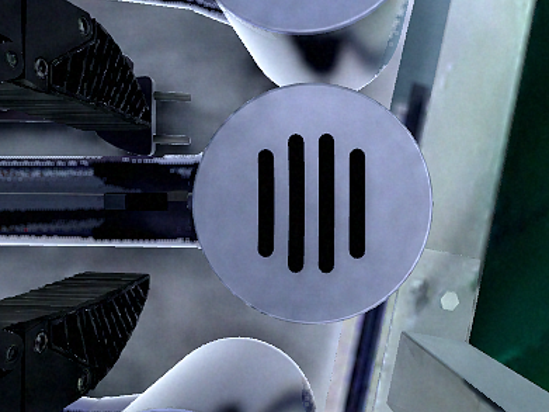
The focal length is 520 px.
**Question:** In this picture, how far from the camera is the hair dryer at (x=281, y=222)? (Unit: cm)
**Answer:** 15.5 centimetres.

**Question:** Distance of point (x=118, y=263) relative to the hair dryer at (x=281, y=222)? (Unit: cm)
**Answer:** Somewhere around 11.8 centimetres.

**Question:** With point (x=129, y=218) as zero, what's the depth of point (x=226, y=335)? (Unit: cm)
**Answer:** Around 6.9 centimetres deeper.

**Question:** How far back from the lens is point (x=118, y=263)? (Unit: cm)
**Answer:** I'd estimate 24.4 centimetres.

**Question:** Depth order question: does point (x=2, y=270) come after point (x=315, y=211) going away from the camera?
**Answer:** Yes

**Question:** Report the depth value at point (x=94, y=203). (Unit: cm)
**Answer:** Depth: 18.1 centimetres.

